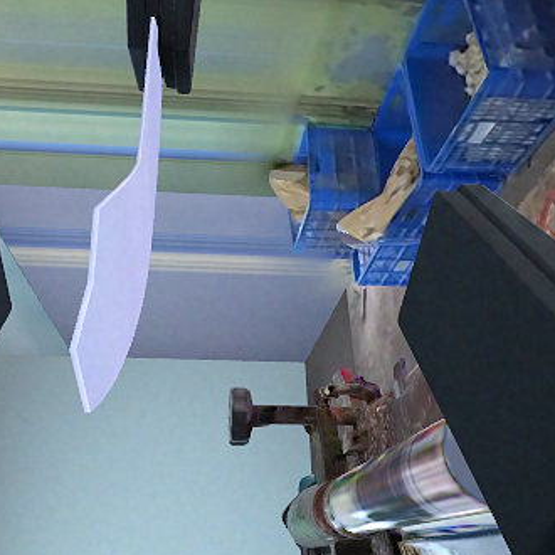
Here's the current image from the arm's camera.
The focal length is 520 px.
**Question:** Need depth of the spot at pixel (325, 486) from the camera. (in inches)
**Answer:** approx. 13.6 in

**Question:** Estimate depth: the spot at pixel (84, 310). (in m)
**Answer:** approx. 0.059 m

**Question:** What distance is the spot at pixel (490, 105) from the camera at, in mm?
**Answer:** approx. 1563 mm

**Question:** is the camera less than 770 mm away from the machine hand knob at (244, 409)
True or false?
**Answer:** true

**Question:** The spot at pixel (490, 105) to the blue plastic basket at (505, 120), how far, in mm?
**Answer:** approx. 94 mm

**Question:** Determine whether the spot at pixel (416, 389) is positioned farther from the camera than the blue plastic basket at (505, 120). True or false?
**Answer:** false

